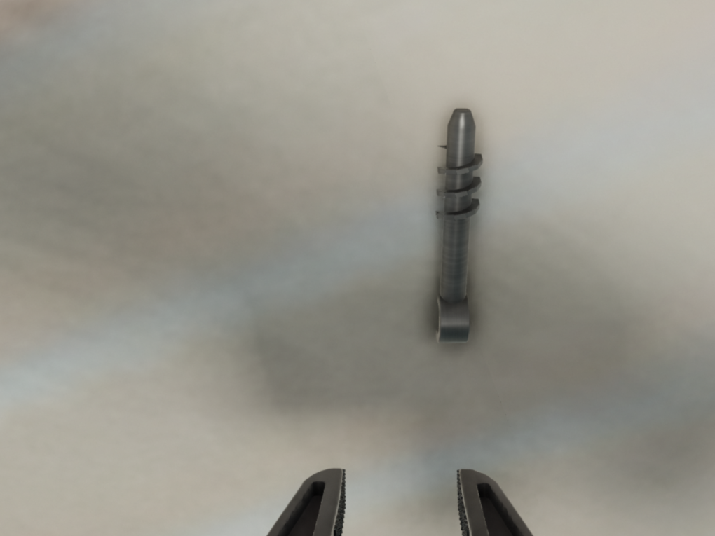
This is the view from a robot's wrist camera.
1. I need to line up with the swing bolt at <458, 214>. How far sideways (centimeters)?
Seen from the wrist camera, the swing bolt at <458, 214> is offset from the fingertips by 1.4 cm right.
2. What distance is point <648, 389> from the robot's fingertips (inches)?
Distance from the claw tips to point <648, 389> is estimated at 3.4 in.
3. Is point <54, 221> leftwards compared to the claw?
Yes
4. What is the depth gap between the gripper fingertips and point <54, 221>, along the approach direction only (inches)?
In the gripper's forward direction, the gap from the tips to point <54, 221> measures 1.1 in.
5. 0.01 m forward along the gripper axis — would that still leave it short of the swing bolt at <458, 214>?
Yes
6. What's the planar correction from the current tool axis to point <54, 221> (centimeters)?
The sideways and vertical offset from the gripper's axis to point <54, 221> is 8.9 cm left and 5.7 cm up.
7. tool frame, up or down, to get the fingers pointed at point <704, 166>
In the tool frame, the vertical direction toward point <704, 166> is up.
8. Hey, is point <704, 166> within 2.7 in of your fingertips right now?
No
